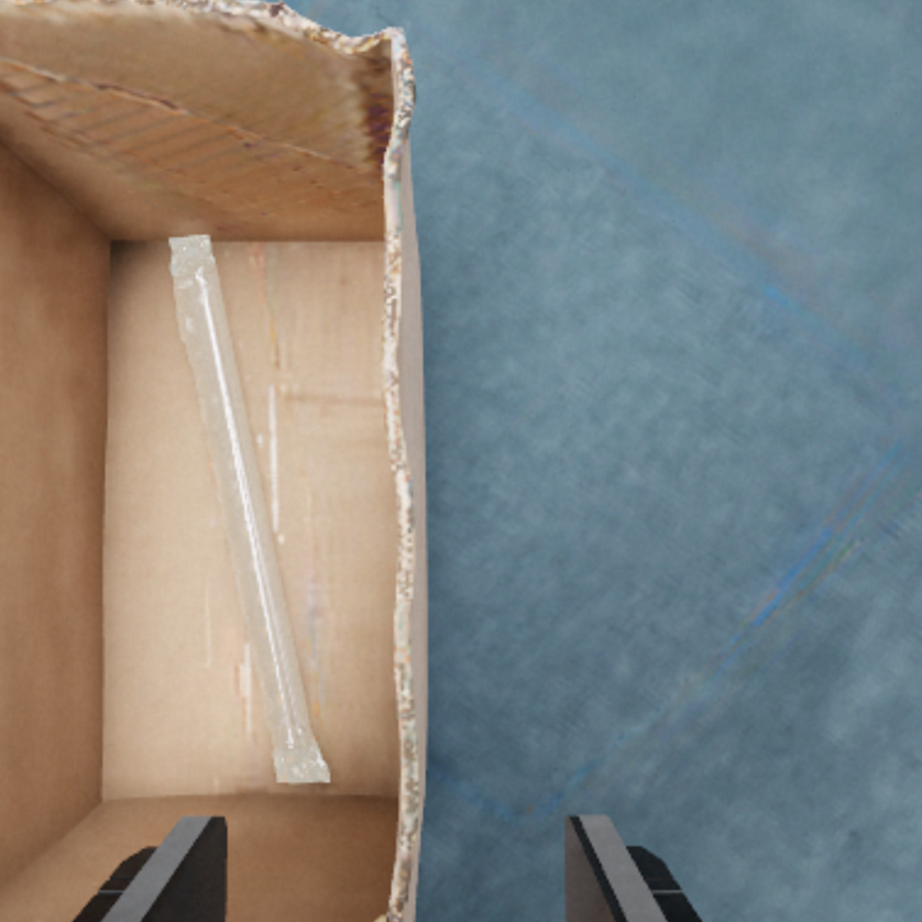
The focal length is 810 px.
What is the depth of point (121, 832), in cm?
28.9
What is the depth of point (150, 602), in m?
0.32
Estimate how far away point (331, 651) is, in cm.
31.8
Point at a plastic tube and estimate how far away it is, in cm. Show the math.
Pixel: (292, 759)
Edge pixels: (183, 237), (304, 782)
Apparent size = √((304 - 183)² + (782 - 237)²) = 558 px
Physical size ≈ 21.5 cm
Distance from the camera = focal length · physical size / apparent size = 810 · 21.5 / 558 = 31.2 cm
